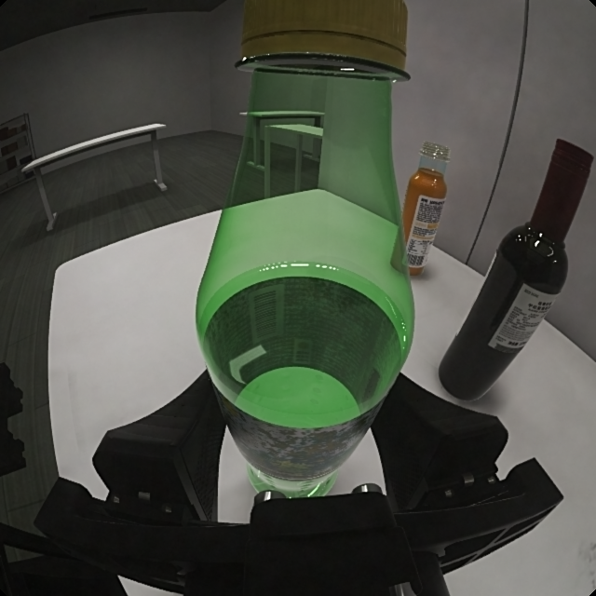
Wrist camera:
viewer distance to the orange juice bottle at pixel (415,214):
13 inches
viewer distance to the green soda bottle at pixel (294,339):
2 inches
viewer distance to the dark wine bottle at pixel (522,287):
6 inches
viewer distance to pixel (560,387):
9 inches
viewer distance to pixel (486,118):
12 inches
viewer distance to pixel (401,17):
1 inch
